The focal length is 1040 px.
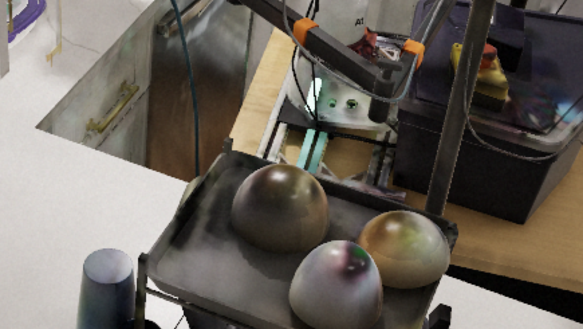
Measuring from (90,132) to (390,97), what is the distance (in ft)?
2.843

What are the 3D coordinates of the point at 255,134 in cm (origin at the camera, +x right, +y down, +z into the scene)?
(-6.8, -5.5, 194.1)

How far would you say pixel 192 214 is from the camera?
1.161 metres

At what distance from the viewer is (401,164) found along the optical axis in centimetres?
183.1

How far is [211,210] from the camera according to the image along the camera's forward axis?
1.170m

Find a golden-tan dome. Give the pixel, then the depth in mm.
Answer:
(397, 249), 1094 mm

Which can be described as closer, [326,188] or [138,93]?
[326,188]

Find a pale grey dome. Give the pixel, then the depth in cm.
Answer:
(347,302), 102.6 cm

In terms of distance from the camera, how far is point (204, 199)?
1.183m

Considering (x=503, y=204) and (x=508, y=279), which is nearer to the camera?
(x=503, y=204)

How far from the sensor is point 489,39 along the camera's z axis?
1.809 meters

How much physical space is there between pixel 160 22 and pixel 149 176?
56.0 centimetres

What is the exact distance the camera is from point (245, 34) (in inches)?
104.39

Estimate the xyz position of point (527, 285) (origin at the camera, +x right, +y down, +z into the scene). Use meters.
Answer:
(0.540, 0.276, 2.419)

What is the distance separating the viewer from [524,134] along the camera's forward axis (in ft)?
5.554

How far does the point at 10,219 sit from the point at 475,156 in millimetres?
777

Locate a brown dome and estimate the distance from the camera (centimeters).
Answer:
(291, 211), 111.2 centimeters

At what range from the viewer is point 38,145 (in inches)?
61.29

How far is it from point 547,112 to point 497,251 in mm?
248

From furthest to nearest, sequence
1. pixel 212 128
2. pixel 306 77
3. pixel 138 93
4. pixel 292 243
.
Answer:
pixel 212 128, pixel 138 93, pixel 306 77, pixel 292 243
